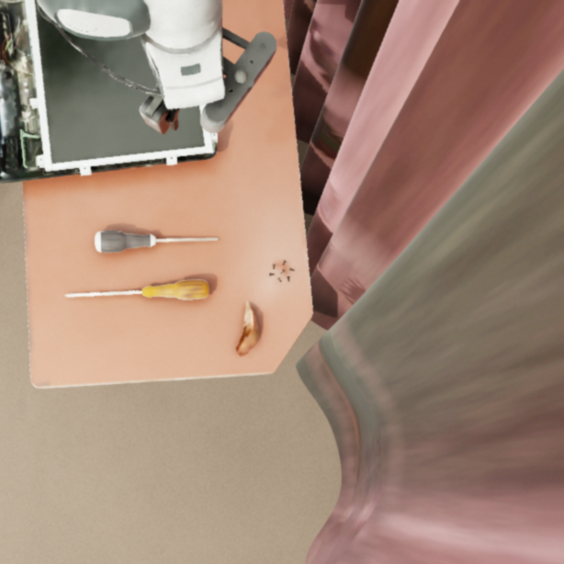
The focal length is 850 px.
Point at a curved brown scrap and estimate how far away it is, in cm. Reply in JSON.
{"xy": [252, 336], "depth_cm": 127.0}
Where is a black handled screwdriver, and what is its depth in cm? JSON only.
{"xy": [114, 239], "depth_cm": 127.7}
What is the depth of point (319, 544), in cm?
148.0
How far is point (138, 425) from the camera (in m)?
1.735
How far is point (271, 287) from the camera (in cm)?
130.3
